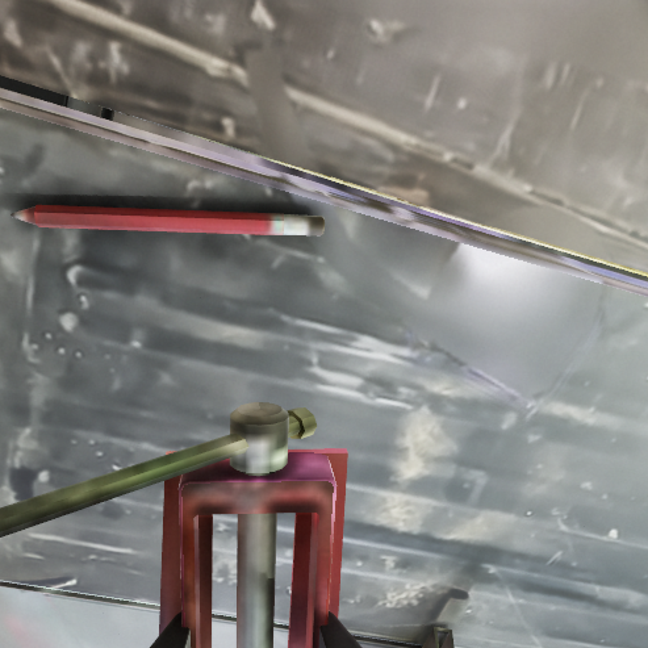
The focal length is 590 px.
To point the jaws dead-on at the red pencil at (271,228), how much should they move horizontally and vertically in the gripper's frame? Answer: Right by 0.7 cm, then up by 6.3 cm.
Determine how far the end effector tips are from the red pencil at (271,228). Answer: 15.8 cm.
